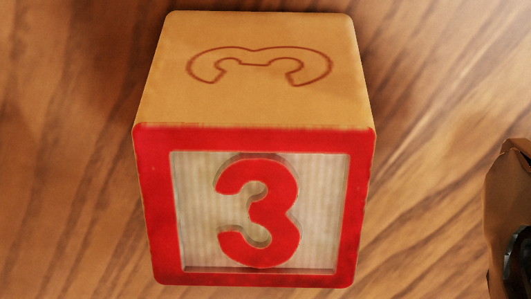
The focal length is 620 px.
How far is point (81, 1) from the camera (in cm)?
9.6
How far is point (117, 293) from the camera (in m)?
0.140
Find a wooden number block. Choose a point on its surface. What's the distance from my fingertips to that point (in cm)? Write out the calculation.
Where the fingertips would meet: at (234, 172), depth ≈ 9.4 cm
Wooden number block: at (288, 162), depth ≈ 7.7 cm
Forward = object depth - fingertip depth = 7.7 - 9.4 = -1.7 cm
Right of the fingertips ≈ 0.8 cm
Down from the fingertips ≈ -0.2 cm
Distance = √(forward² + right² + down²) = √((-1.7)² + 0.8² + (-0.2)²) = 1.9 cm
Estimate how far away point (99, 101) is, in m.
0.108
